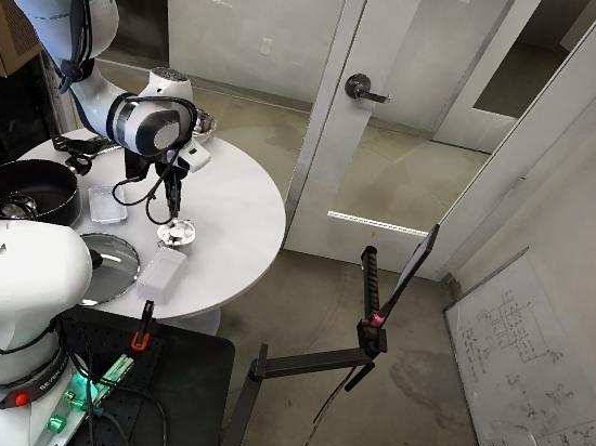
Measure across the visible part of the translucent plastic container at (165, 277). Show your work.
True size ≈ 9.5 cm
Endpoints: (147, 266), (177, 285)
Size in pixels = √((177 - 147)² + (285 - 266)²) = 36 px
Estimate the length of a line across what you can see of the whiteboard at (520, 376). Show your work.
True size ≈ 52.4 cm
Endpoints: (463, 391), (578, 362)
Size in pixels = √((578 - 463)² + (391 - 362)²) = 119 px
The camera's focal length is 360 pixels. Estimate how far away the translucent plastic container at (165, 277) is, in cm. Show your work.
Depth = focal length · true size / size in pixels = 360 · 9.5 / 36 = 95.0 cm
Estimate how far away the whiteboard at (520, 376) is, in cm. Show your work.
Depth = focal length · true size / size in pixels = 360 · 52.4 / 119 = 158.5 cm
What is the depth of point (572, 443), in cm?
123.6
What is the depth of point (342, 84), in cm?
139.1
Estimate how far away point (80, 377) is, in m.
0.590
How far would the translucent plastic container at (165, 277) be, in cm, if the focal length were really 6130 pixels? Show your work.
Depth = focal length · true size / size in pixels = 6130 · 9.5 / 36 = 1617.6 cm
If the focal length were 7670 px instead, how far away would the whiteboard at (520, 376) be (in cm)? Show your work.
Depth = focal length · true size / size in pixels = 7670 · 52.4 / 119 = 3377.4 cm
